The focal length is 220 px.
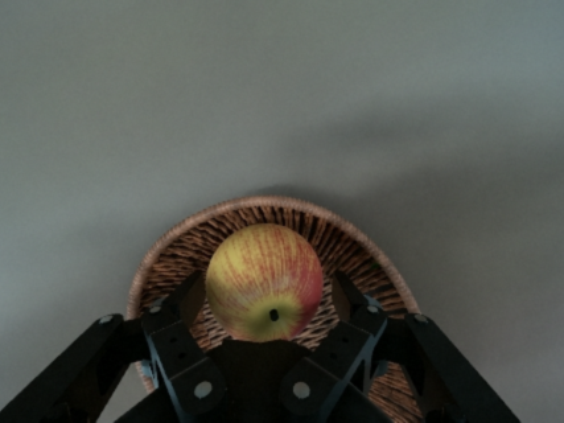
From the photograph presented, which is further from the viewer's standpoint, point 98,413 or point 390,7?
point 390,7

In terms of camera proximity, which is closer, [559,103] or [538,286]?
[559,103]

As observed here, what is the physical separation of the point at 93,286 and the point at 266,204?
0.564 feet

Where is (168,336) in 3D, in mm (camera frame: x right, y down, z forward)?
(-43, 47, 80)

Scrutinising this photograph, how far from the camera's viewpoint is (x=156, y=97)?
0.154 metres

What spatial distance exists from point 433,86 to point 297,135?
0.337 feet

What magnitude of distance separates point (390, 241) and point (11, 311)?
0.331 m

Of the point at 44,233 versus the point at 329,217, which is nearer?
the point at 329,217

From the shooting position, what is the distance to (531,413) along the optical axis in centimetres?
22.4

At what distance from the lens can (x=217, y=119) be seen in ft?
0.521

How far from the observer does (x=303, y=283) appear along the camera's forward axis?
114 mm

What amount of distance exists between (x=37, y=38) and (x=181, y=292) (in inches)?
7.85

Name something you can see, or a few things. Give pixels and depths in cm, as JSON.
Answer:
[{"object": "apple", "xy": [280, 284], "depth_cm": 10.9}]

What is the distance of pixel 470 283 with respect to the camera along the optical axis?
19.3 cm

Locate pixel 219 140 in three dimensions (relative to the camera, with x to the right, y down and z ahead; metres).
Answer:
(-0.047, -0.053, 0.162)

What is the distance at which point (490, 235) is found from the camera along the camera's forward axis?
0.185 metres

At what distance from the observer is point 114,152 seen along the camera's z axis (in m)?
0.160

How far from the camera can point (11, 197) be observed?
0.164 metres
